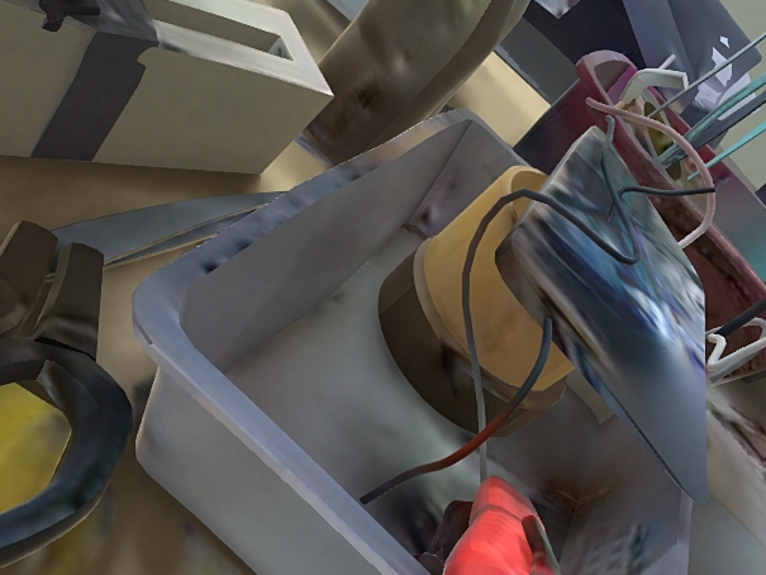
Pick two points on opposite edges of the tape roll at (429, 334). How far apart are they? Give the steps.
Real span ≈ 6.8 cm
Opposite edges: (402, 261), (446, 419)
Span in the image = √((446 - 402)² + (419 - 261)²) = 164 px
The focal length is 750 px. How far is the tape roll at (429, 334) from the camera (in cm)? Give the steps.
Distance from the camera = focal length · real span / span in the image = 750 · 6.8 / 164 = 31.1 cm
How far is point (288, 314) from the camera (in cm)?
25.8
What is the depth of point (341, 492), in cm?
16.1
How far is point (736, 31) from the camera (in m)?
0.785
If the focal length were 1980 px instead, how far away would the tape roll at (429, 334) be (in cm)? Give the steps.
Distance from the camera = focal length · real span / span in the image = 1980 · 6.8 / 164 = 82.1 cm
